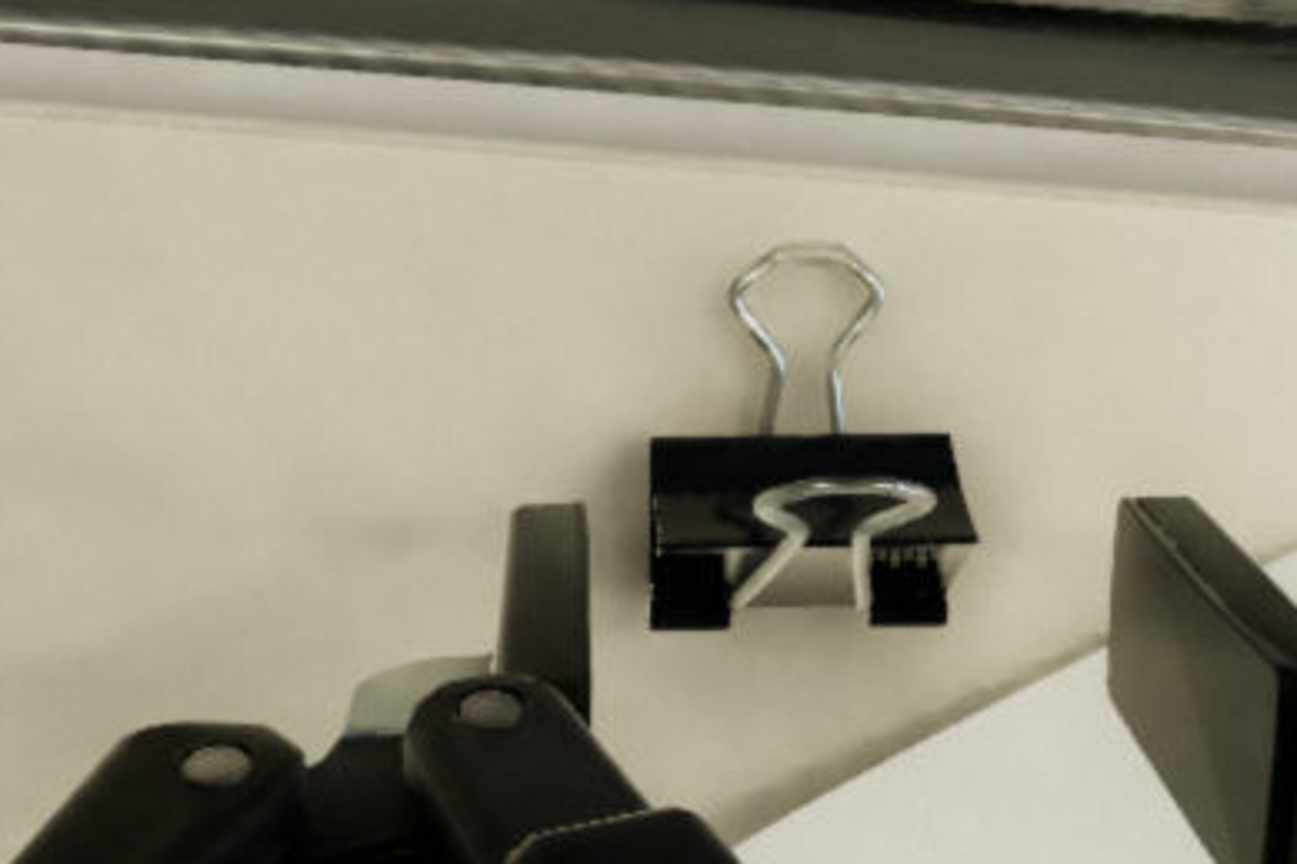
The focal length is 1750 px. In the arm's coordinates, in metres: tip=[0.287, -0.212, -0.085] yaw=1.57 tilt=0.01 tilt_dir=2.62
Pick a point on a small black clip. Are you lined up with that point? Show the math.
Small black clip: pixel (725, 492)
Going straight down, the gripper lands at: (837, 554)
Error right in the image ≈ -0.011 m
Error up in the image ≈ 0.005 m
Image right, in the arm's axes = (cos(yaw), sin(yaw)) = (cos(1.57), sin(1.57)) = (0.001, 1.000)
Image up, in the arm's axes = (-sin(yaw), cos(yaw)) = (-1.000, 0.001)
Move = error right × image right + error up × image up = -0.011 × (0.001, 1.000) + 0.005 × (-1.000, 0.001) = (-0.005, -0.011) m
New position = tip + move = (0.287, -0.212) + (-0.005, -0.011) = (0.282, -0.223) m
Length of the move = √((-0.005)² + (-0.011)²) = 0.012 m
Lined up (within 0.02 m)? 0.012 < 0.02, so yes
